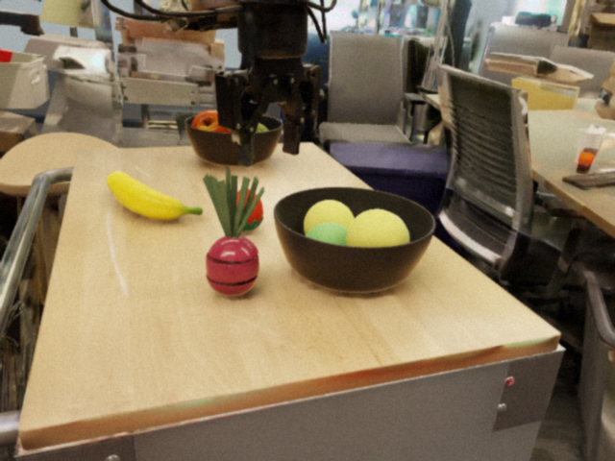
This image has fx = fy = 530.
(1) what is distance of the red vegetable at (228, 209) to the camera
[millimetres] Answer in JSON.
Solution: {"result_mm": 484}
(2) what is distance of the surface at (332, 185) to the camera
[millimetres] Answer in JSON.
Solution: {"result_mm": 843}
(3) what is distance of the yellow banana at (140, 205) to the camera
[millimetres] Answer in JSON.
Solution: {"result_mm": 669}
